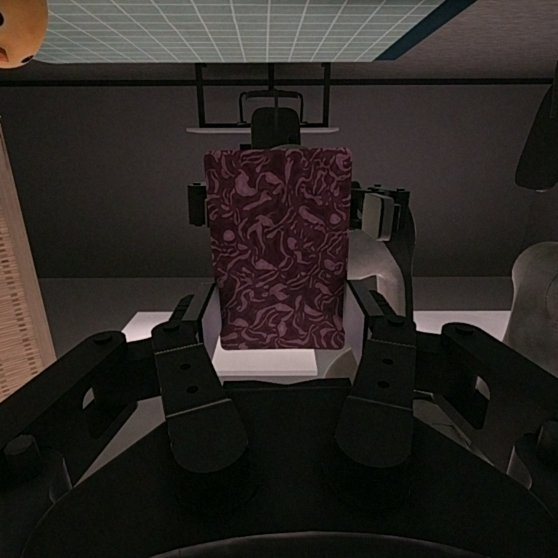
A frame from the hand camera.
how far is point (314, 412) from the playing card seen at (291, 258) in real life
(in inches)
3.2 in
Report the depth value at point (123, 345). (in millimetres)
105 mm
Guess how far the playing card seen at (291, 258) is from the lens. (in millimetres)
151 mm
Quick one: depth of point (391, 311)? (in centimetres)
13.1 cm
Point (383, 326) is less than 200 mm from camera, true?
yes
